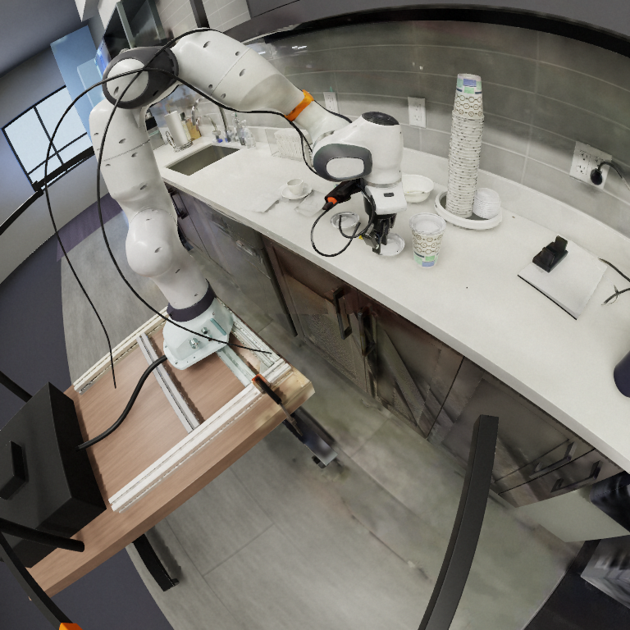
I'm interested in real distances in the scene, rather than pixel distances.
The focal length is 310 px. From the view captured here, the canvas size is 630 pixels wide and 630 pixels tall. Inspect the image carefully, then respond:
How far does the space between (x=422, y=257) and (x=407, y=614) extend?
1330 millimetres

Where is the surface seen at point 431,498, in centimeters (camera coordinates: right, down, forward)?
(49.1, 77.5, 107.7)

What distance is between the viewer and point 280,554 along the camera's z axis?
3.363ft

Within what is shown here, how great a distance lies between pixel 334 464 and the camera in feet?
4.14

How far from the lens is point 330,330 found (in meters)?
1.23

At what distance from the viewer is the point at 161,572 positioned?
0.87 metres

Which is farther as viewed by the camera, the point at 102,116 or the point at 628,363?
the point at 628,363

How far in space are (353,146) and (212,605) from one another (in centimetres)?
171.5

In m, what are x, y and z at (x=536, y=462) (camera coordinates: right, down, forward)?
(0.612, 0.408, 0.628)

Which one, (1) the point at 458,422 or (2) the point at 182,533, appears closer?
(1) the point at 458,422

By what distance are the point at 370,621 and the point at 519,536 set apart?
27.85 inches

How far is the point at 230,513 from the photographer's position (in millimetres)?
1169

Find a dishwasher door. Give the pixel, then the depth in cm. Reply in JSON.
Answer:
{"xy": [253, 276], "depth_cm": 147.9}

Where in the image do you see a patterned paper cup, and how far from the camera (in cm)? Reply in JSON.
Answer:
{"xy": [428, 257], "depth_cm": 71.5}

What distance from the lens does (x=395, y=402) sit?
1175 mm

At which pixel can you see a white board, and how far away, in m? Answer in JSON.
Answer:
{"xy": [552, 274], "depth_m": 0.649}

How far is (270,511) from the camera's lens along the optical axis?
3.804ft

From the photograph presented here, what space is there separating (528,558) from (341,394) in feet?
3.99

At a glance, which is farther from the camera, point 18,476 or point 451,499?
point 451,499

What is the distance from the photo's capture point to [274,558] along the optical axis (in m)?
1.01
